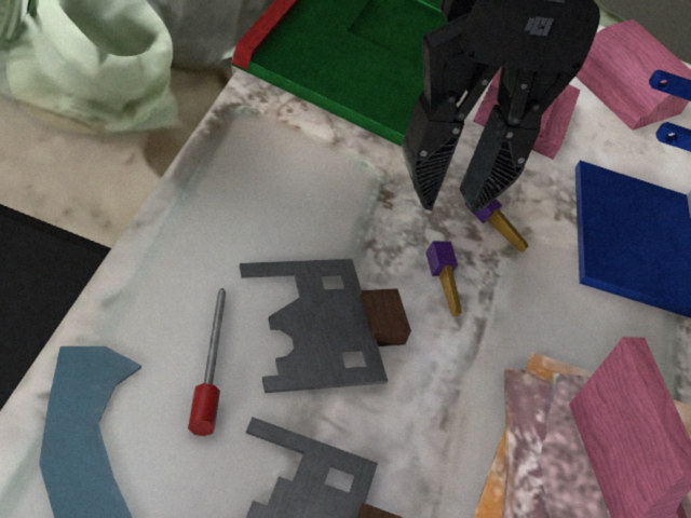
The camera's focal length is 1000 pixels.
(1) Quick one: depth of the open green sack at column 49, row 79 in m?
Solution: 1.74
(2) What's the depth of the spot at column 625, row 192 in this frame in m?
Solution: 0.79
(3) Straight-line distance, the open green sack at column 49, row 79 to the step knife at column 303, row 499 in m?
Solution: 1.37
